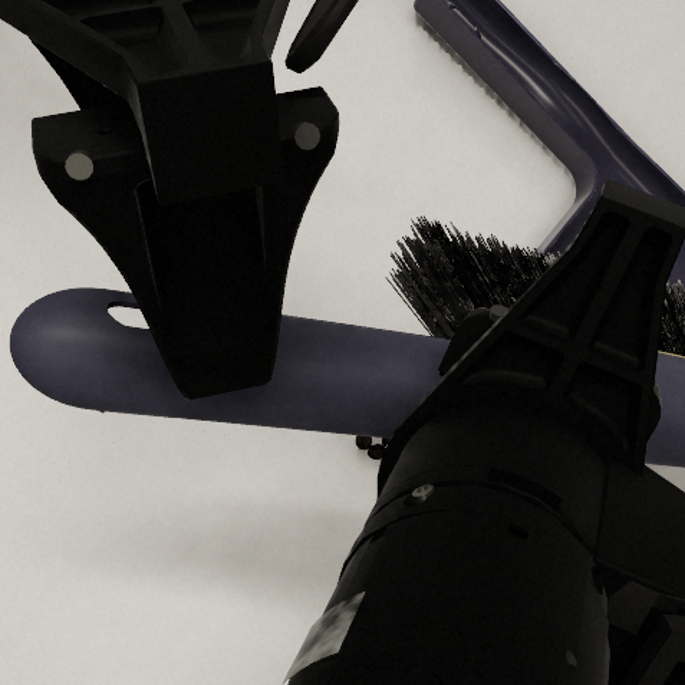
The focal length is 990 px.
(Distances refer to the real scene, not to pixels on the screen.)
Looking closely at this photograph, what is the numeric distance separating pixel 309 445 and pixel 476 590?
0.33 meters

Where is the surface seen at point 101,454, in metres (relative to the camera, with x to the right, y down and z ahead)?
(-0.117, 0.054, 0.473)

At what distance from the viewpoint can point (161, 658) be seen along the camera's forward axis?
0.46 metres

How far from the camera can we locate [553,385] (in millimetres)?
240

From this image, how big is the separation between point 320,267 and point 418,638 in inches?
14.73

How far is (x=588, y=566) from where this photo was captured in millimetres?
201

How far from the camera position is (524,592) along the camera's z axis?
6.92 inches

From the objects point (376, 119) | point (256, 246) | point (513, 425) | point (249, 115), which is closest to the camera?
point (249, 115)

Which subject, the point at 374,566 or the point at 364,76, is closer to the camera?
the point at 374,566

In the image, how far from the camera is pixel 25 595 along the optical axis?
1.481ft

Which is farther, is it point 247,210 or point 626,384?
point 626,384

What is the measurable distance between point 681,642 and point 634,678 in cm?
1.4

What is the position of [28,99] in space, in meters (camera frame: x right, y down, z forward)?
(-0.157, -0.121, 0.498)

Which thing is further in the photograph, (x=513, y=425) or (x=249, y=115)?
(x=513, y=425)

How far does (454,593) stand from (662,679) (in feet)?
0.20

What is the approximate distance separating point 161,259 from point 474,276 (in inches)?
7.44

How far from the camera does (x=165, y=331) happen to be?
8.49 inches

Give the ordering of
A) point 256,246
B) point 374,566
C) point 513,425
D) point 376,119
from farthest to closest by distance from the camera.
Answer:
point 376,119 > point 513,425 > point 256,246 > point 374,566

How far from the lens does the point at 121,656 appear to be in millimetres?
457

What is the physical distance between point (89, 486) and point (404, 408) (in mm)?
240

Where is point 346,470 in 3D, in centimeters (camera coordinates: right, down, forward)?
(0.2, 6.5, 50.5)

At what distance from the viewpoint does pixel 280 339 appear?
26.7 centimetres

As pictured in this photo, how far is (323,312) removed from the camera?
51.8 cm
